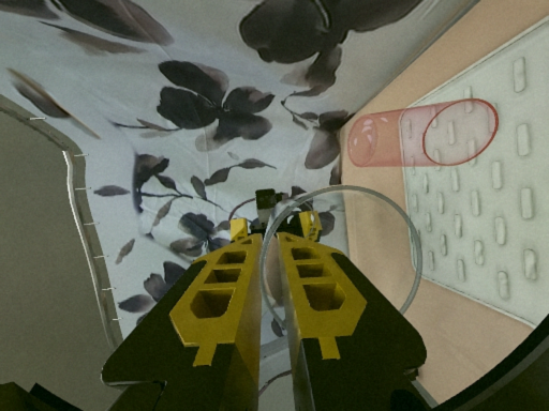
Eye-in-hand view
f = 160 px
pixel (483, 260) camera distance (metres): 0.213
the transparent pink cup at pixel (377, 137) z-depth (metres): 0.182
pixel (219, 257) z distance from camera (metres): 0.068
